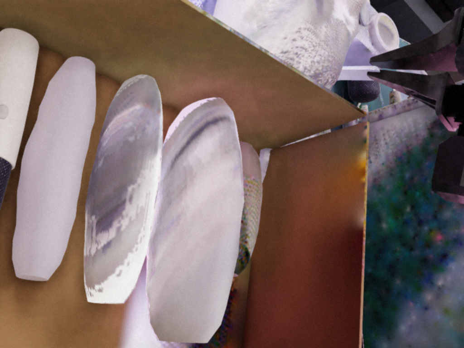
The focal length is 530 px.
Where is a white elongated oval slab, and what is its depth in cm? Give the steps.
Position in the image: (185, 200)
Endpoints: (178, 342), (216, 97)
Size in the image = sqrt((216 - 178)^2 + (342 - 97)^2) = 248 px
Actual size: about 15.0 cm
Depth = focal length * actual size / size in the image = 530 * 15.0 / 248 = 32.1 cm
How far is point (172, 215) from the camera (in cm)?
32.6
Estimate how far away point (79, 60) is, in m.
0.32
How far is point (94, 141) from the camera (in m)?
0.35
